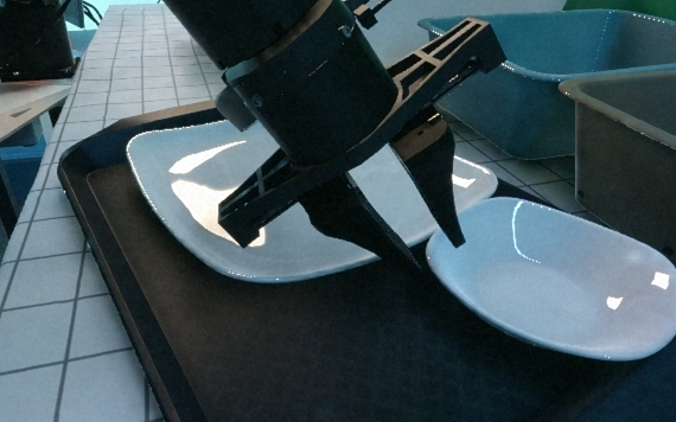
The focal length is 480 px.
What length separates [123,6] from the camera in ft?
3.390

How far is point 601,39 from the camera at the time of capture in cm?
64.1

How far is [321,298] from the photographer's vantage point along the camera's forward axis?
0.942 ft

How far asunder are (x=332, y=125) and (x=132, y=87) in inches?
19.80

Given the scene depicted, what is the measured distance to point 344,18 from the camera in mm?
180

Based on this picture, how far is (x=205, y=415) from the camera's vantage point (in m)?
0.217

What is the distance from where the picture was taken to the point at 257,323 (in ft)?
0.876

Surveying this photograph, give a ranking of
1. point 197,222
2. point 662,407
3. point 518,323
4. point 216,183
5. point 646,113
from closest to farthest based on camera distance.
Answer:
point 662,407 → point 518,323 → point 197,222 → point 216,183 → point 646,113

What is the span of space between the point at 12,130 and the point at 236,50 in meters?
0.435

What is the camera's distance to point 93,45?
748 mm

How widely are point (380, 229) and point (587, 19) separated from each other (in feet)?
1.834

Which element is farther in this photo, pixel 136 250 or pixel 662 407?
pixel 136 250

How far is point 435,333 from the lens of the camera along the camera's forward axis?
27.0 centimetres

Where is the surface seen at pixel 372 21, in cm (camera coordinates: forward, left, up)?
(19.1, -1.4, 7.5)

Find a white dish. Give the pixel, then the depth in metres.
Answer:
[557,276], 0.312 metres

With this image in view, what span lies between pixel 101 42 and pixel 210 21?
0.734 metres

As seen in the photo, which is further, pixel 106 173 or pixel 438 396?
pixel 106 173

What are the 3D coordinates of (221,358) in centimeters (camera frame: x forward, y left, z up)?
(24.5, 6.1, -7.6)
